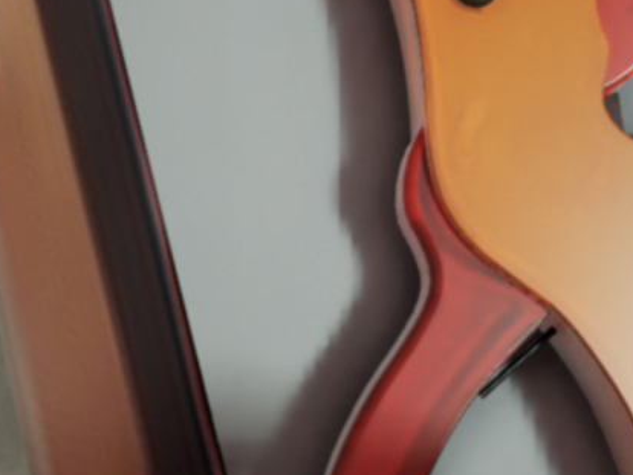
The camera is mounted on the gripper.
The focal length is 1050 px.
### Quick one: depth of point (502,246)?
Around 165 millimeters

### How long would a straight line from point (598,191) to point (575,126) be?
Around 11 millimeters

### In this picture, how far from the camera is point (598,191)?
Around 167 millimeters

